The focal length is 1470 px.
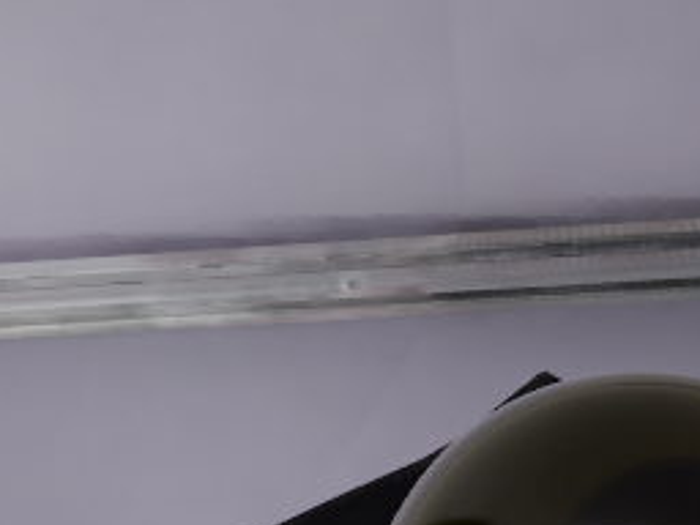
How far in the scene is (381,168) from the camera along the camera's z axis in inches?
27.39

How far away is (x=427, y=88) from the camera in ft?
2.14

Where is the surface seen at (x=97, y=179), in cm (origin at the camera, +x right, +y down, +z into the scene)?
(-12.3, -4.0, 70.8)

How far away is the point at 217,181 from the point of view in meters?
0.71

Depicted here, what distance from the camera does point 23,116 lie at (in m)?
0.67

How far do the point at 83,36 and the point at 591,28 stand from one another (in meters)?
0.22

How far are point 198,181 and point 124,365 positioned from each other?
10.2 cm

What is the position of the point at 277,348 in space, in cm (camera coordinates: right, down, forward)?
(-3.6, 4.3, 72.7)

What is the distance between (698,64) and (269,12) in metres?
0.19

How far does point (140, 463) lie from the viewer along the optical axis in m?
0.70

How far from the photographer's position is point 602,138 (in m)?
0.68

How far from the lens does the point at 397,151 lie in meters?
0.69

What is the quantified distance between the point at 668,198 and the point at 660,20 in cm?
11.7

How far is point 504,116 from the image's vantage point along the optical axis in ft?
2.18

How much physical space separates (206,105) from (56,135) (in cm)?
7.6

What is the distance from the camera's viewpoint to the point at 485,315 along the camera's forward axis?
28.38 inches

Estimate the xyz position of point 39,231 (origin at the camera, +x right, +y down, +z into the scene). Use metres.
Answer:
(-0.158, -0.016, 0.741)

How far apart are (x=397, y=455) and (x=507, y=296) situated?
0.307 feet
